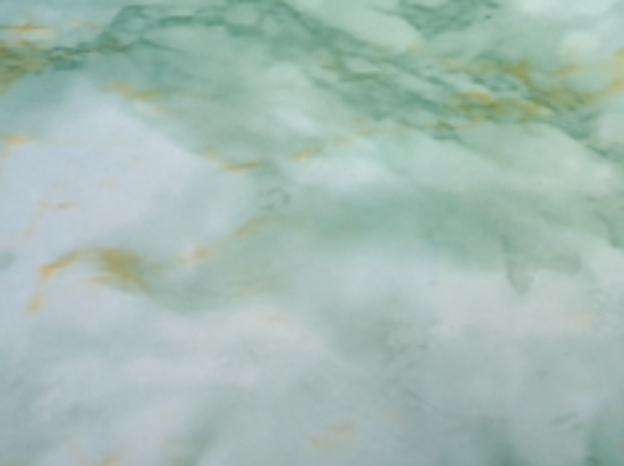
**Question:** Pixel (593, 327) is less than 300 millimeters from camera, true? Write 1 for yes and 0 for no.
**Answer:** 1

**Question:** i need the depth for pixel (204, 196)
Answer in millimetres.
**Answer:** 238

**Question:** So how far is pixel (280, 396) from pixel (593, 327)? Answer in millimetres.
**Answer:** 61

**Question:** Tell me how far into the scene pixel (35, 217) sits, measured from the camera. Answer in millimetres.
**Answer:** 239

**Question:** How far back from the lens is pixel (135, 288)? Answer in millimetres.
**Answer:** 231

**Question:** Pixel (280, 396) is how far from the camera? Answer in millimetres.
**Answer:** 219

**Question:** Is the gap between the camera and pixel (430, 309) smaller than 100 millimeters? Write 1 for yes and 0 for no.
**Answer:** 0

